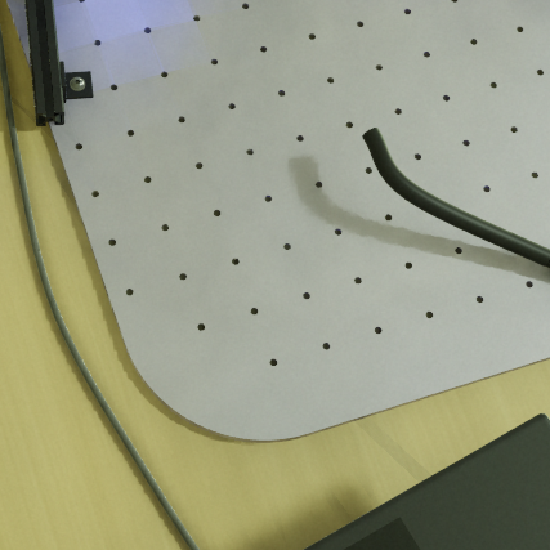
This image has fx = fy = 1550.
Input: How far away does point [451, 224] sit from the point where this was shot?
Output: The distance between the lens and point [451, 224] is 106.7 centimetres.
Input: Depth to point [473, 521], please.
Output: Relative to the camera, point [473, 521] sits at a depth of 91.9 centimetres.
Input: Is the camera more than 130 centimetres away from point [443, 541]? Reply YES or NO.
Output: NO.
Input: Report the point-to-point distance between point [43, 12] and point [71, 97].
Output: Measured in 3D, the distance from point [43, 12] to point [71, 97] is 6.7 centimetres.
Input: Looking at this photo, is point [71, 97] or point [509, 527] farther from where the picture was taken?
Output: In terms of distance to the camera, between point [71, 97] and point [509, 527] the larger belongs to point [71, 97].
